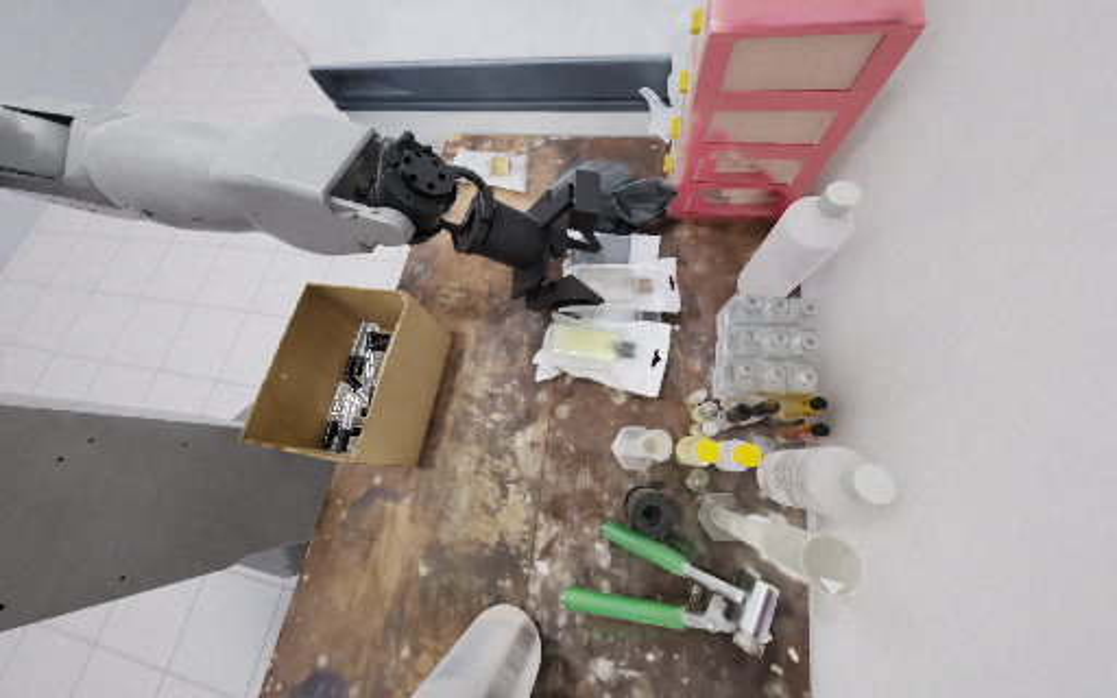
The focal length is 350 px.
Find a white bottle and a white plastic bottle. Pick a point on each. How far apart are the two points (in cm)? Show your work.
White bottle: at (843, 483), depth ≈ 25.8 cm
White plastic bottle: at (769, 269), depth ≈ 37.2 cm
Difference in the image plane ≈ 18.4 cm
Depth difference = 37.2 − 25.8 = 11.4 cm
Distance = √(difference in the image plane² + depth difference²) = √(18.4² + 11.4²) = 21.6 cm
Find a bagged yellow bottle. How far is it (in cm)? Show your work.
Pixel: (631, 356)
Edge pixels: (547, 341), (664, 361)
Span in pixels = √((664 − 547)² + (361 − 341)²) = 119 px
True span ≈ 13.6 cm
Depth = focal length × true span ÷ span in pixels = 350 × 13.6 ÷ 119 = 40.0 cm
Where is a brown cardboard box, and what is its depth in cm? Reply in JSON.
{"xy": [308, 358], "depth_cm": 40.6}
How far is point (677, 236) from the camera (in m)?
0.482
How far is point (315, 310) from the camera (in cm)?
40.4
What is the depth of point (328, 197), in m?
0.277
